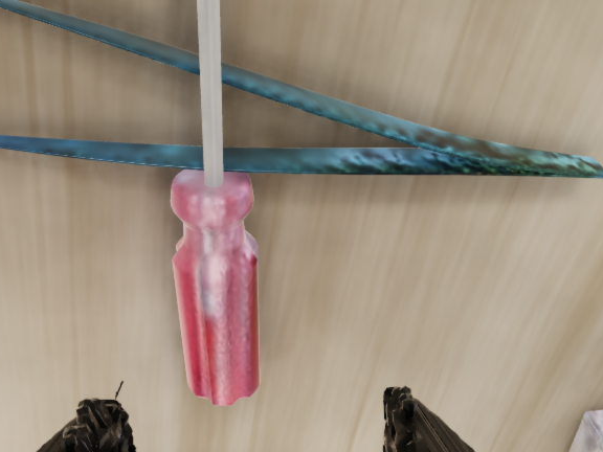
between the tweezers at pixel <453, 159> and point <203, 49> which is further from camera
tweezers at pixel <453, 159>

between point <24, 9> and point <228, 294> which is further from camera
point <228, 294>

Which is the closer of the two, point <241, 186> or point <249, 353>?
point <241, 186>

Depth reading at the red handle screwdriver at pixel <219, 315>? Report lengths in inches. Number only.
4.9

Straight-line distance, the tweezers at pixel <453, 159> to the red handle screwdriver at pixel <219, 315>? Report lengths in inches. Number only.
2.0

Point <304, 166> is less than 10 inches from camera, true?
Yep.

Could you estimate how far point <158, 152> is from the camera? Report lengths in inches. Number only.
4.5

